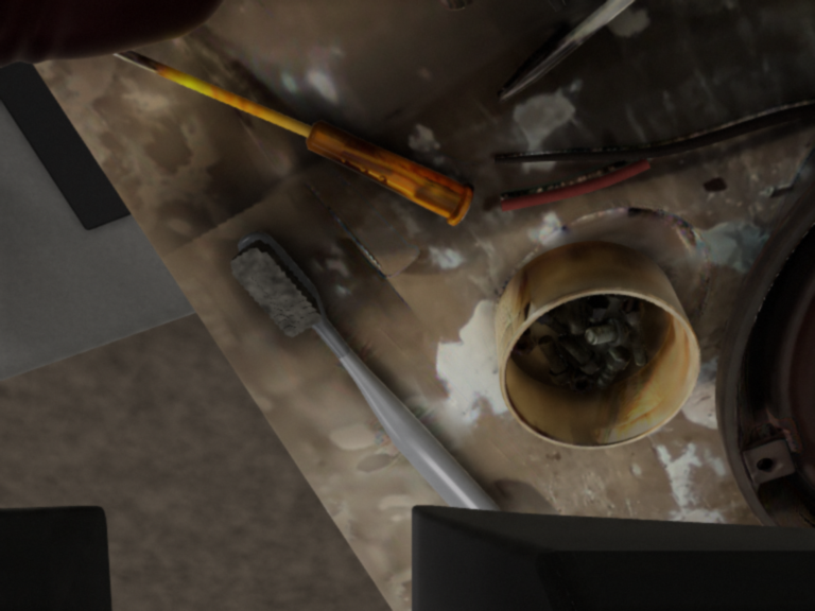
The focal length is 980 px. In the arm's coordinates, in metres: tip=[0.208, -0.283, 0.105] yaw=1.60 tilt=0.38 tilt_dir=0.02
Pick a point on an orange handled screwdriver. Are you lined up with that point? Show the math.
Orange handled screwdriver: pixel (414, 185)
Going straight down, the gripper lands at: (354, 14)
Gap right in the image ≈ 0.017 m
Gap up in the image ≈ -0.047 m
Image right, in the arm's axes = (cos(yaw), sin(yaw)) = (cos(1.60), sin(1.60)) = (-0.029, 1.000)
Image up, in the arm's axes = (-sin(yaw), cos(yaw)) = (-1.000, -0.029)
Move = gap right × image right + gap up × image up = 0.017 × (-0.029, 1.000) + (-0.047) × (-1.000, -0.029) = (0.047, 0.018) m
Target = tip + move = (0.208, -0.283) + (0.047, 0.018) = (0.255, -0.265) m
Distance to move = √(0.047² + 0.018²) = 0.050 m
Lined up (within 0.02 m)? 0.050 ≥ 0.02, so no
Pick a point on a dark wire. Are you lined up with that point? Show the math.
Dark wire: pixel (765, 119)
Going straight down, the gripper lands at: (354, 14)
Gap right in the image ≈ 0.117 m
Gap up in the image ≈ -0.029 m
Image right, in the arm's axes = (cos(yaw), sin(yaw)) = (cos(1.60), sin(1.60)) = (-0.029, 1.000)
Image up, in the arm's axes = (-sin(yaw), cos(yaw)) = (-1.000, -0.029)
Move = gap right × image right + gap up × image up = 0.117 × (-0.029, 1.000) + (-0.029) × (-1.000, -0.029) = (0.026, 0.118) m
Target = tip + move = (0.208, -0.283) + (0.026, 0.118) = (0.234, -0.165) m
Distance to move = √(0.026² + 0.118²) = 0.121 m
Lined up (within 0.02 m)? 0.121 ≥ 0.02, so no
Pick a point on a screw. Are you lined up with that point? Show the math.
Screw: pixel (588, 361)
Going straight down, the gripper lands at: (354, 14)
Gap right in the image ≈ 0.073 m
Gap up in the image ≈ -0.110 m
Image right, in the arm's axes = (cos(yaw), sin(yaw)) = (cos(1.60), sin(1.60)) = (-0.029, 1.000)
Image up, in the arm's axes = (-sin(yaw), cos(yaw)) = (-1.000, -0.029)
Move = gap right × image right + gap up × image up = 0.073 × (-0.029, 1.000) + (-0.110) × (-1.000, -0.029) = (0.108, 0.076) m
Target = tip + move = (0.208, -0.283) + (0.108, 0.076) = (0.316, -0.207) m
Distance to move = √(0.108² + 0.076²) = 0.132 m
Lined up (within 0.02 m)? 0.132 ≥ 0.02, so no
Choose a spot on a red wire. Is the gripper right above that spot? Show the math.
Red wire: pixel (544, 196)
Going straight down, the gripper lands at: (354, 14)
Gap right in the image ≈ 0.055 m
Gap up in the image ≈ -0.054 m
Image right, in the arm's axes = (cos(yaw), sin(yaw)) = (cos(1.60), sin(1.60)) = (-0.029, 1.000)
Image up, in the arm's axes = (-sin(yaw), cos(yaw)) = (-1.000, -0.029)
Move = gap right × image right + gap up × image up = 0.055 × (-0.029, 1.000) + (-0.054) × (-1.000, -0.029) = (0.052, 0.057) m
Target = tip + move = (0.208, -0.283) + (0.052, 0.057) = (0.260, -0.226) m
Distance to move = √(0.052² + 0.057²) = 0.077 m
Lined up (within 0.02 m)? 0.077 ≥ 0.02, so no
